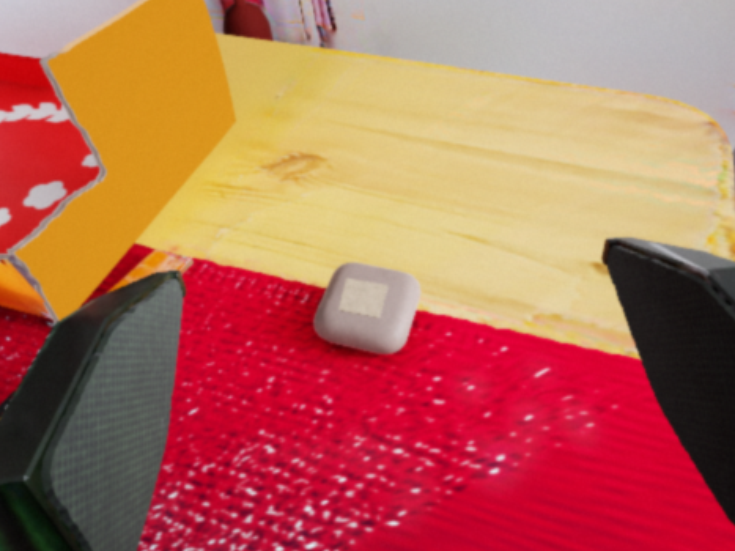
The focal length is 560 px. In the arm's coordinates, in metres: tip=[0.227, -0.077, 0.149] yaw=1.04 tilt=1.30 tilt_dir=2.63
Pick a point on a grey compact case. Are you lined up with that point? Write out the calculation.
Grey compact case: pixel (386, 320)
Where the gripper would land, going straight down: (415, 516)
Offset right in the picture: about -0.004 m
Offset up in the picture: about 0.092 m
Picture right, in the arm's axes = (cos(yaw), sin(yaw)) = (cos(1.04), sin(1.04)) = (0.506, 0.862)
Picture up, in the arm's axes = (-sin(yaw), cos(yaw)) = (-0.862, 0.506)
Move = offset right * picture right + offset up * picture up = -0.004 * (0.506, 0.862) + 0.092 * (-0.862, 0.506) = (-0.081, 0.043) m
New position = tip + move = (0.227, -0.077) + (-0.081, 0.043) = (0.146, -0.034) m
Length of the move = sqrt((-0.081)^2 + 0.043^2) = 0.092 m
Lined up (within 0.02 m)? 0.092 >= 0.02, so no
